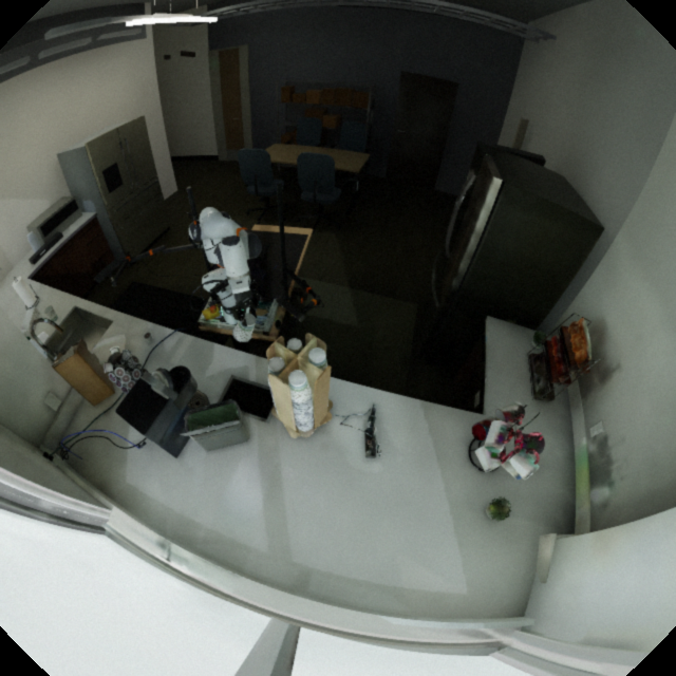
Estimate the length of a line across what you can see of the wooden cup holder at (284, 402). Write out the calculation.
True size ~ 21.5 cm
Edge pixels: (271, 388), (329, 383)
Size in pixels = sqrt((329 - 271)**2 + (388 - 383)**2) = 58 px
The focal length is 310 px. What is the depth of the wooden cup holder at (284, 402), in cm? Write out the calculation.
Distance = focal length * true size / size in pixels = 310 * 21.5 / 58 = 114.9 cm
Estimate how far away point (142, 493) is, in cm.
109.0
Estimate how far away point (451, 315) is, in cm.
216.1
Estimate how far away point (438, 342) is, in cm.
243.1
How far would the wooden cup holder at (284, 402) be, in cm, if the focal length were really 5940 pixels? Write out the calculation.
Distance = focal length * true size / size in pixels = 5940 * 21.5 / 58 = 2201.9 cm
